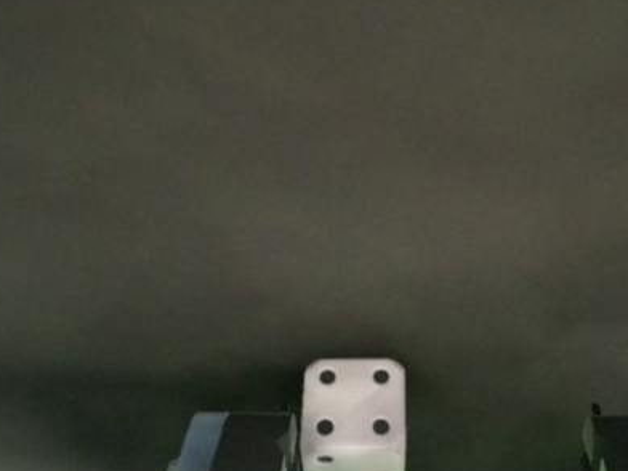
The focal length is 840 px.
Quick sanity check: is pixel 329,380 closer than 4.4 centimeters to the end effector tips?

Yes

